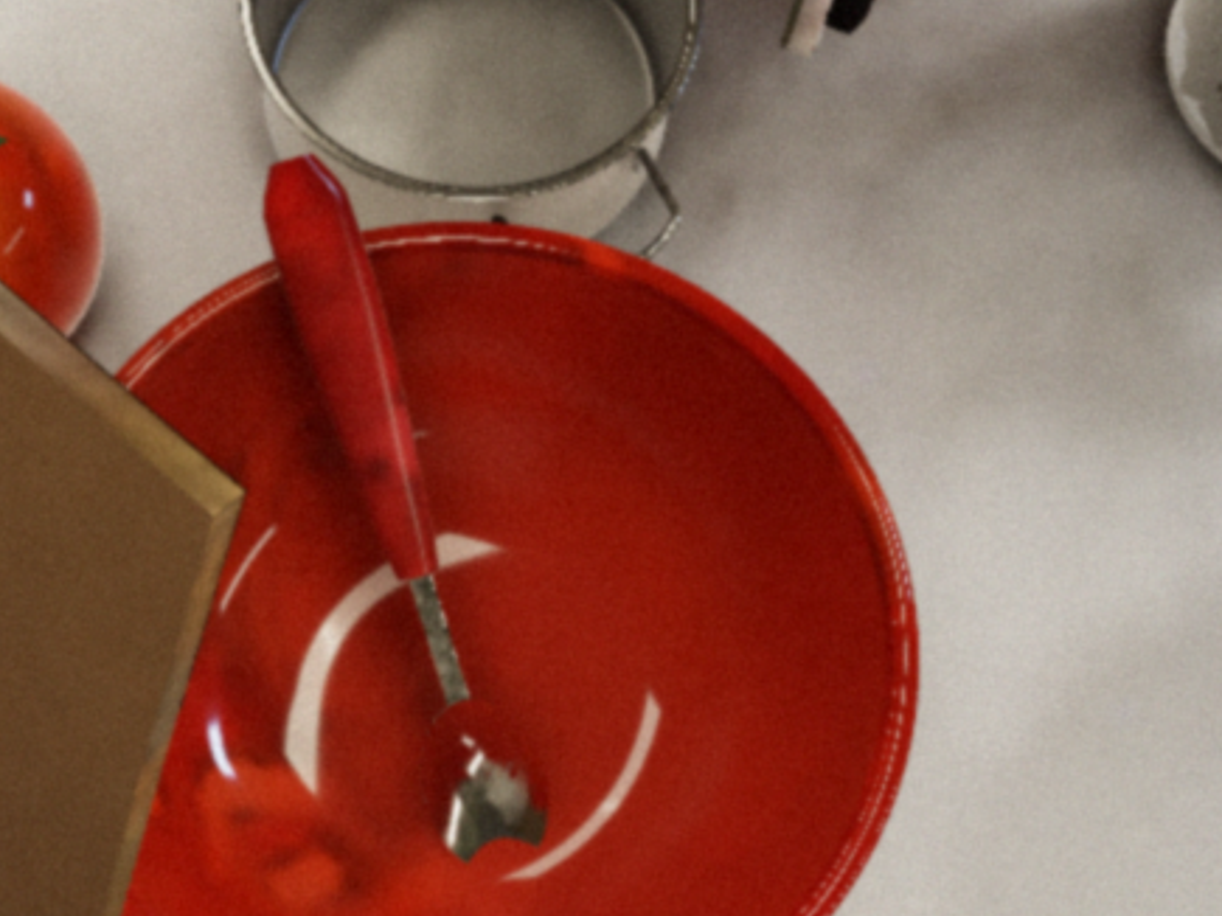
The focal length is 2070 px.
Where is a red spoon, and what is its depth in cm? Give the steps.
Location: (498, 802)
Opposite edges: (308, 154), (499, 839)
Apparent size = √((499 - 308)² + (839 - 154)²) = 711 px
Real size ≈ 13.6 cm
Distance from the camera = focal length × real size / apparent size = 2070 × 13.6 / 711 = 39.6 cm
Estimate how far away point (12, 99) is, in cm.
41.7
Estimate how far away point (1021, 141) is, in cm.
46.8
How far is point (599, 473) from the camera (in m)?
0.421
